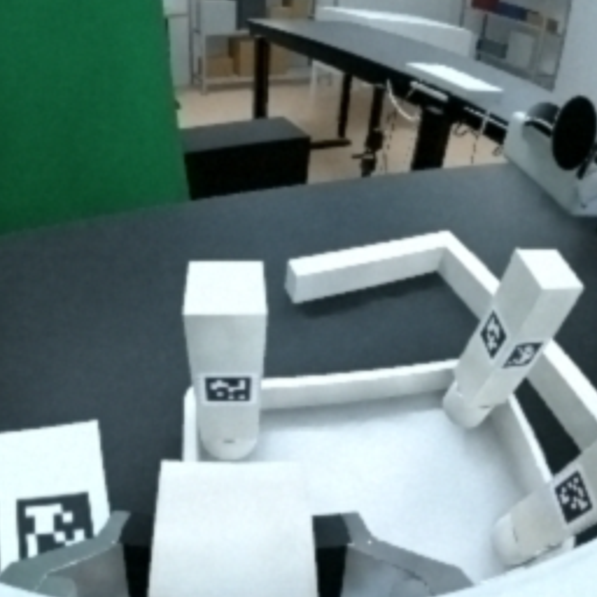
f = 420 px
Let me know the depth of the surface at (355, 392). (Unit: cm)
around 26.2 centimeters
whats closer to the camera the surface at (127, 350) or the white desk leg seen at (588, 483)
the white desk leg seen at (588, 483)
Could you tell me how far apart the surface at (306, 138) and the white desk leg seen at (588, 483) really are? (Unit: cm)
around 132.2 centimeters
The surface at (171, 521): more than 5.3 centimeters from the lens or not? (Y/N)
Y
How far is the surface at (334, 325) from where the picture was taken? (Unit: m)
around 0.328 meters
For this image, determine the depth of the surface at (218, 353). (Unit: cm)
around 16.0 centimeters
